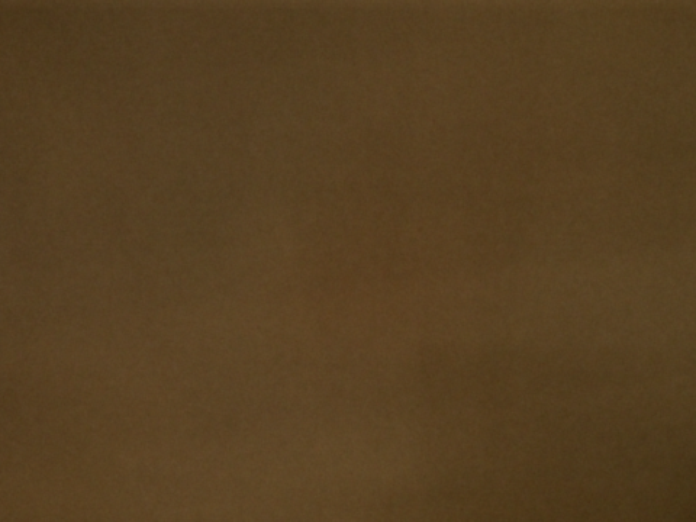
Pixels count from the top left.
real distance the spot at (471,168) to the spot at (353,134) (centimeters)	0.7
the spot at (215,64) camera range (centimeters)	2.6
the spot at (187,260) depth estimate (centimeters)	2.9
